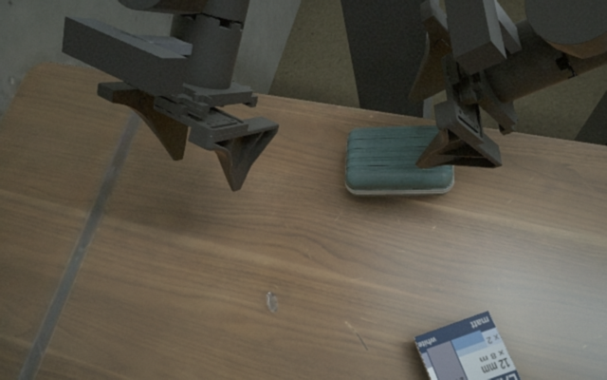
Q: Estimate the distance between the camera and the spot at (518, 157). Answer in a sentence.
A: Looking through the camera, the spot at (518, 157) is about 57.5 centimeters away.
Q: Quick one: depth of the spot at (584, 345)? Answer in a sentence.
A: The spot at (584, 345) has a depth from the camera of 49.2 centimeters.
Q: How much more depth does the spot at (294, 75) have than the spot at (367, 289)? Answer in a sentence.
A: Along the optical axis, the spot at (294, 75) is offset behind the spot at (367, 289) by 117.6 centimeters.
Q: depth of the spot at (519, 51)
Answer in a sentence.
A: Looking through the camera, the spot at (519, 51) is about 37.1 centimeters away.
